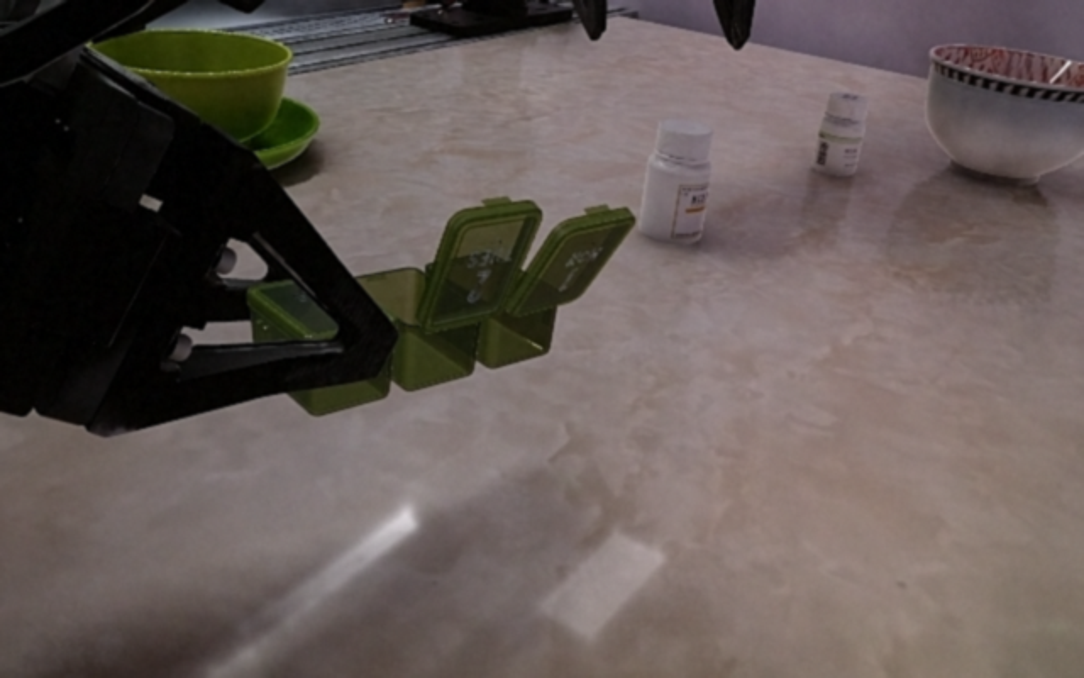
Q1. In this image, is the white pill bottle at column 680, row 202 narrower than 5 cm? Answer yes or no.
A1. Yes.

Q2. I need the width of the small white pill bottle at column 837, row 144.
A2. 2.9 cm.

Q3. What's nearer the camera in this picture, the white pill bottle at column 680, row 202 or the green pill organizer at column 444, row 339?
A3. The green pill organizer.

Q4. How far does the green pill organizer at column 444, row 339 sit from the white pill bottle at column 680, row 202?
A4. 26.4 cm.

